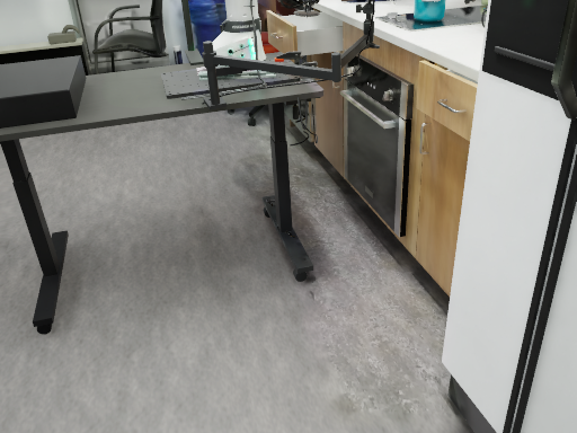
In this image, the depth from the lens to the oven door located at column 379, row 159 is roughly 2.1 m.
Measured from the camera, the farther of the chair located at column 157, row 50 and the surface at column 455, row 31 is the chair located at column 157, row 50.
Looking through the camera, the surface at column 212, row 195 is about 2.8 m away.
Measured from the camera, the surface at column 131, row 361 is 1.8 m away.
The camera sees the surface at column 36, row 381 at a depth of 1.8 m.
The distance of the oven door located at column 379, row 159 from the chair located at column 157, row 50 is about 2.4 m.
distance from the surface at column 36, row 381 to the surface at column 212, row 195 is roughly 1.3 m
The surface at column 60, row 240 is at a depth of 2.4 m.
